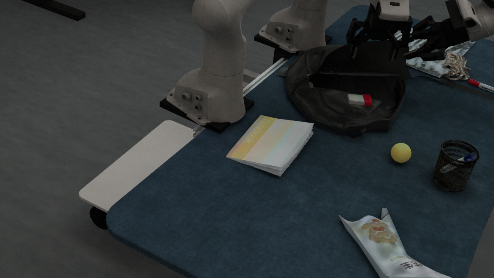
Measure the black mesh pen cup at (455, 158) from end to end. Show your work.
Real size ≈ 12.8 cm
Edges: (442, 189), (464, 141)
Size in the image = sqrt((464 - 442)^2 + (189 - 141)^2) = 53 px
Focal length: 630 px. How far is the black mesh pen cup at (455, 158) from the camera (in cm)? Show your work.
Depth = focal length * real size / size in the image = 630 * 12.8 / 53 = 152.2 cm
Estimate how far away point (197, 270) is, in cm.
127.2
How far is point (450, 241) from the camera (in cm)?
138.1
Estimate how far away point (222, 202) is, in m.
1.44
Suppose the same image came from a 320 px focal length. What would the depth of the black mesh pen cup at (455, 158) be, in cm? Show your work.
Depth = focal length * real size / size in the image = 320 * 12.8 / 53 = 77.3 cm
